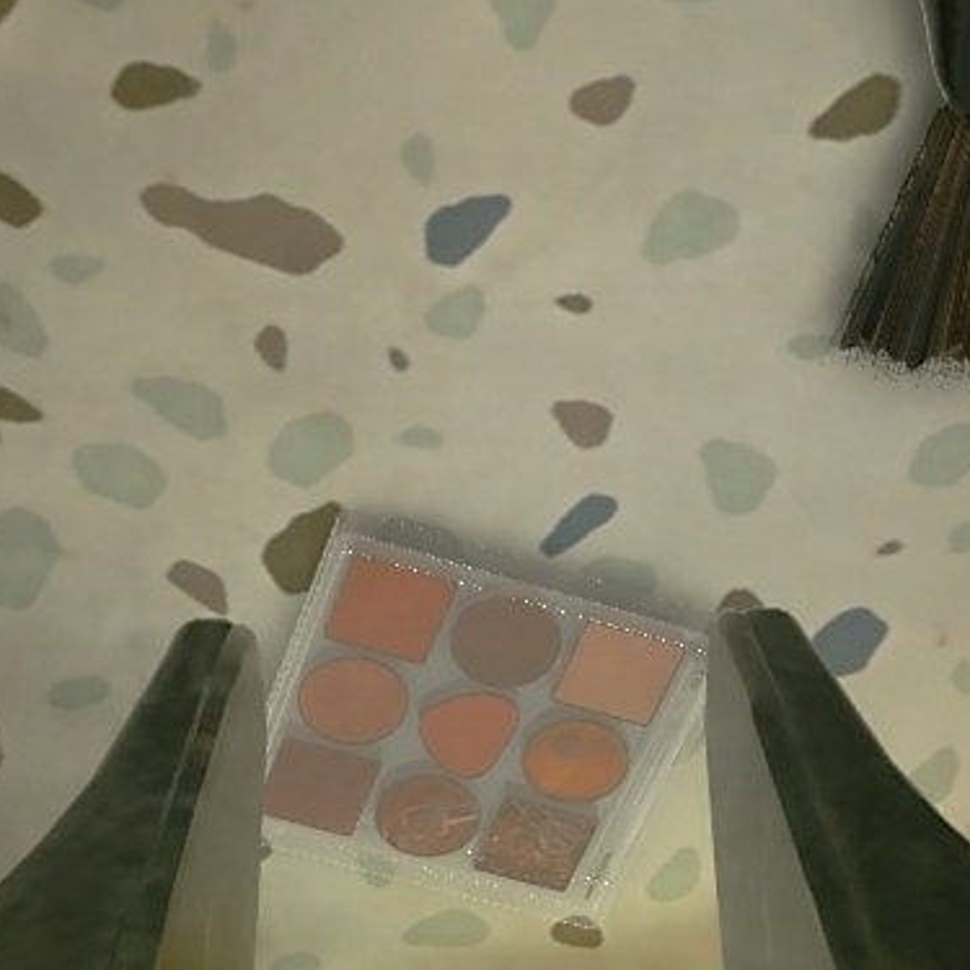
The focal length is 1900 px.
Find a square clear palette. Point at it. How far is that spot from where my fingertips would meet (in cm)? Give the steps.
Where the fingertips would meet: at (497, 757), depth ≈ 15.8 cm
Square clear palette: at (464, 764), depth ≈ 32.9 cm
Ahead = object depth - fingertip depth = 32.9 - 15.8 = 17.1 cm
Right of the fingertips ≈ -0.4 cm
Down from the fingertips ≈ 3.8 cm
Straight-line distance = sqrt(ahead^2 + right^2 + down^2) = sqrt(17.1^2 + (-0.4)^2 + 3.8^2) = 17.5 cm
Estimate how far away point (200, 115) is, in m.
0.284
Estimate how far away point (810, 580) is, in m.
0.326
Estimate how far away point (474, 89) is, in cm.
28.3
